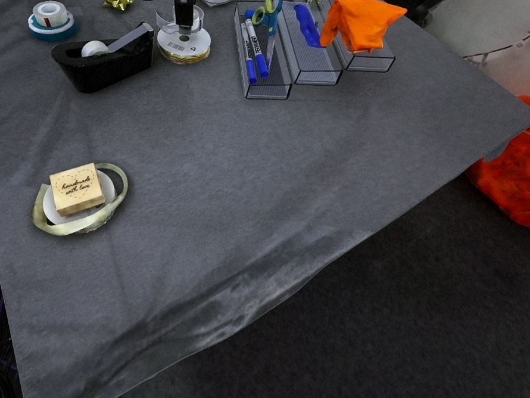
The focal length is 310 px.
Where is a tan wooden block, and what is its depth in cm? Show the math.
Location: (79, 195)
Edges: (70, 169), (82, 210)
Apparent size = sqrt((82 - 70)^2 + (210 - 169)^2) = 43 px
Actual size ≈ 5.3 cm
Depth = focal length * actual size / apparent size = 310 * 5.3 / 43 = 38.2 cm
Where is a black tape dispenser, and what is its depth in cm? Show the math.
Location: (92, 76)
Edges: (62, 71), (153, 47)
Apparent size = sqrt((153 - 62)^2 + (71 - 47)^2) = 94 px
Actual size ≈ 14.8 cm
Depth = focal length * actual size / apparent size = 310 * 14.8 / 94 = 48.8 cm
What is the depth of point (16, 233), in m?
0.371
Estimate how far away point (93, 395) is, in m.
0.291
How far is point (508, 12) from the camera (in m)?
1.499
